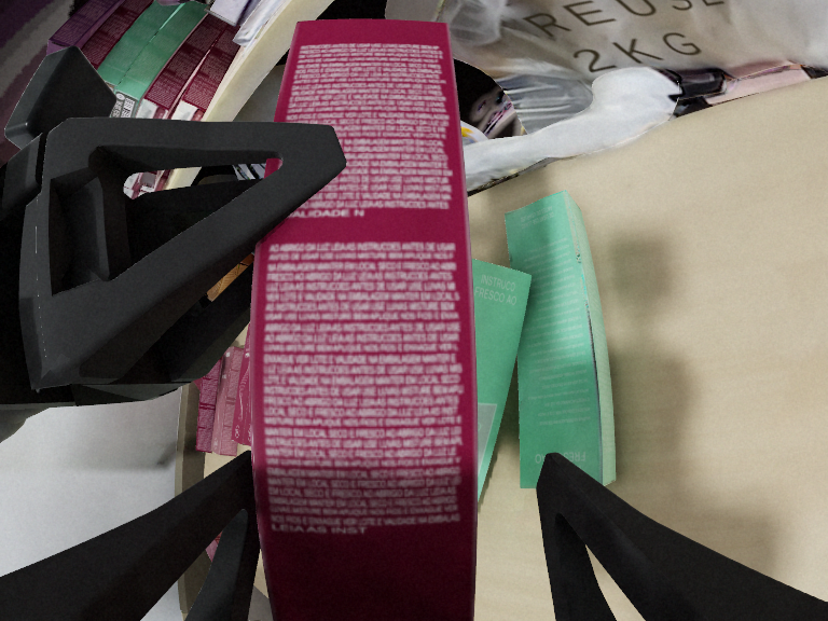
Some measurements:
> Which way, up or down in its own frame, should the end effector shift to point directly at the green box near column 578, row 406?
In the tool frame, pointing straight at the green box near column 578, row 406 requires the gripper to move down.
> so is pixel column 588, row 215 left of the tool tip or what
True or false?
false
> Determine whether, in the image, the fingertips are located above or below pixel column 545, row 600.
The fingertips appear above pixel column 545, row 600 in the image.
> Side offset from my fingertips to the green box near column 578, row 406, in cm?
Maybe 8.7 cm to the right.
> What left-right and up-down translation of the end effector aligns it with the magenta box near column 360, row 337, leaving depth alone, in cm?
Approximately 0.8 cm to the left and 3.5 cm up.
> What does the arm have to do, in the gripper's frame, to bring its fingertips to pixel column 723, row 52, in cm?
19.7 cm to the right, 16.3 cm up and 13.0 cm forward.
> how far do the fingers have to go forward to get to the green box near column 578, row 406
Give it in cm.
I'd say 8.0 cm.
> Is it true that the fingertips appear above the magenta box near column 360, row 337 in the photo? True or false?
False.
